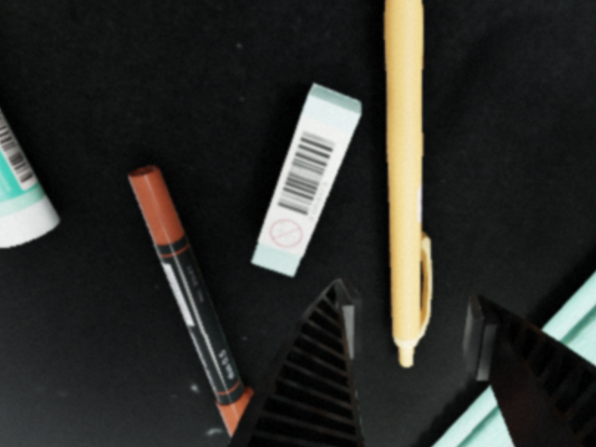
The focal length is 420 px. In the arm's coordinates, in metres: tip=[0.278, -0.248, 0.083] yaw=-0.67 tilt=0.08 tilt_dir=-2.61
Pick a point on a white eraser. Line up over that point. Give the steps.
White eraser: pixel (285, 253)
Where the gripper would land: (379, 208)
Error right in the image ≈ -0.030 m
Error up in the image ≈ -0.009 m
Image right, in the arm's axes = (cos(yaw), sin(yaw)) = (cos(-0.67), sin(-0.67)) = (0.784, -0.621)
Image up, in the arm's axes = (-sin(yaw), cos(yaw)) = (0.621, 0.784)
Move = error right × image right + error up × image up = -0.030 × (0.784, -0.621) + (-0.009) × (0.621, 0.784) = (-0.029, 0.012) m
Goal = tip + move = (0.278, -0.248) + (-0.029, 0.012) = (0.249, -0.236) m
Length of the move = √((-0.029)² + 0.012²) = 0.031 m
Lined up already (within 0.02 m)? 0.031 ≥ 0.02, so no
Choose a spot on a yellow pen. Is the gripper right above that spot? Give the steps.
Yellow pen: pixel (406, 61)
Where the gripper would land: (379, 208)
Error right in the image ≈ 0.005 m
Error up in the image ≈ 0.050 m
Image right, in the arm's axes = (cos(yaw), sin(yaw)) = (cos(-0.67), sin(-0.67)) = (0.784, -0.621)
Image up, in the arm's axes = (-sin(yaw), cos(yaw)) = (0.621, 0.784)
Move = error right × image right + error up × image up = 0.005 × (0.784, -0.621) + 0.050 × (0.621, 0.784) = (0.035, 0.036) m
Goal = tip + move = (0.278, -0.248) + (0.035, 0.036) = (0.313, -0.212) m
Length of the move = √(0.035² + 0.036²) = 0.050 m
Lined up (within 0.02 m)? 0.050 ≥ 0.02, so no
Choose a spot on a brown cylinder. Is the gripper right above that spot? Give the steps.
Brown cylinder: pixel (163, 210)
Where the gripper would land: (379, 208)
Error right in the image ≈ -0.070 m
Error up in the image ≈ 0.003 m
Image right, in the arm's axes = (cos(yaw), sin(yaw)) = (cos(-0.67), sin(-0.67)) = (0.784, -0.621)
Image up, in the arm's axes = (-sin(yaw), cos(yaw)) = (0.621, 0.784)
Move = error right × image right + error up × image up = -0.070 × (0.784, -0.621) + 0.003 × (0.621, 0.784) = (-0.053, 0.046) m
Goal = tip + move = (0.278, -0.248) + (-0.053, 0.046) = (0.225, -0.202) m
Length of the move = √((-0.053)² + 0.046²) = 0.070 m
Lined up (within 0.02 m)? 0.070 ≥ 0.02, so no
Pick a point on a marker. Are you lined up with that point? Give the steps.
Marker: pixel (204, 331)
Where the gripper would land: (379, 208)
Error right in the image ≈ -0.063 m
Error up in the image ≈ -0.046 m
Image right, in the arm's axes = (cos(yaw), sin(yaw)) = (cos(-0.67), sin(-0.67)) = (0.784, -0.621)
Image up, in the arm's axes = (-sin(yaw), cos(yaw)) = (0.621, 0.784)
Move = error right × image right + error up × image up = -0.063 × (0.784, -0.621) + (-0.046) × (0.621, 0.784) = (-0.078, 0.003) m
Goal = tip + move = (0.278, -0.248) + (-0.078, 0.003) = (0.200, -0.245) m
Length of the move = √((-0.078)² + 0.003²) = 0.078 m
Lined up (within 0.02 m)? 0.078 ≥ 0.02, so no
